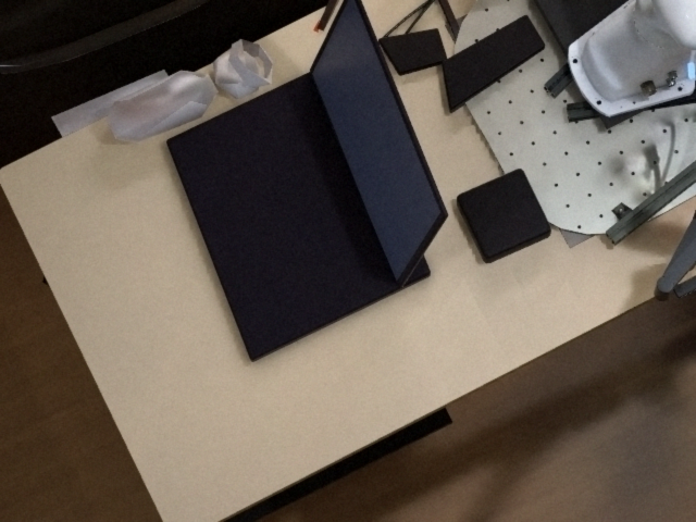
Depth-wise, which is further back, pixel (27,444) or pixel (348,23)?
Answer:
pixel (27,444)
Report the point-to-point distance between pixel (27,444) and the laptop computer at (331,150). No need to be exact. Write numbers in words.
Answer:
one hundred one centimetres
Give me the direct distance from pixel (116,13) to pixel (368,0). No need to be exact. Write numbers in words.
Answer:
forty-three centimetres
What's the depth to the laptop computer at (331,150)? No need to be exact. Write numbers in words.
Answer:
four hundred sixty-two centimetres
